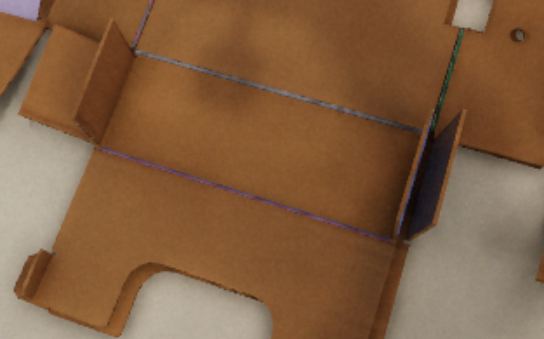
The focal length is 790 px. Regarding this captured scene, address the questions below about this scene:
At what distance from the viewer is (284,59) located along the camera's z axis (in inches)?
24.94

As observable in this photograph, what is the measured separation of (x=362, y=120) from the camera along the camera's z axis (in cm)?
61.6

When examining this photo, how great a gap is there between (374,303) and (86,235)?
0.22 meters

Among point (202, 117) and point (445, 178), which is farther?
point (202, 117)

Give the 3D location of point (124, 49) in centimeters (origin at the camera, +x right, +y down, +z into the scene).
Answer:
(-11.6, -9.4, 61.2)

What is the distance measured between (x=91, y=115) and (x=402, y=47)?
24.7 centimetres

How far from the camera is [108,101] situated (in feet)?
2.02

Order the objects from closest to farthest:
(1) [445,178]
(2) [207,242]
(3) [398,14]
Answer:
1. (1) [445,178]
2. (2) [207,242]
3. (3) [398,14]

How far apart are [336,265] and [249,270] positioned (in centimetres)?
6.3

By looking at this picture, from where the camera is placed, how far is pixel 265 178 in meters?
0.61

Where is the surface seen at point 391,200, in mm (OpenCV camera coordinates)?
(88, 23, 600)

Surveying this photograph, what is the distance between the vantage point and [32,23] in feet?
2.18

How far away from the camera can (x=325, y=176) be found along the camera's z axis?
0.61 meters

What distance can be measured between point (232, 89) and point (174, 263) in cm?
14.5

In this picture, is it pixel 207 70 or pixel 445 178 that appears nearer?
pixel 445 178

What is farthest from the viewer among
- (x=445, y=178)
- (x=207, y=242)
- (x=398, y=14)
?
(x=398, y=14)

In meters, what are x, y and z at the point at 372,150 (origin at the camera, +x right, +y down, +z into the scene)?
(0.075, -0.015, 0.610)

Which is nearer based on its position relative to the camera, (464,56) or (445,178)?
(445,178)

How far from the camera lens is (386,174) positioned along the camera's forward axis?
60.5 cm

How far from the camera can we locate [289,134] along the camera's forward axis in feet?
2.03

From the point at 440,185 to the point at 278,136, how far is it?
0.460 feet

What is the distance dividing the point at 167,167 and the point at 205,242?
0.07 metres

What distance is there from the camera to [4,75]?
2.081 ft
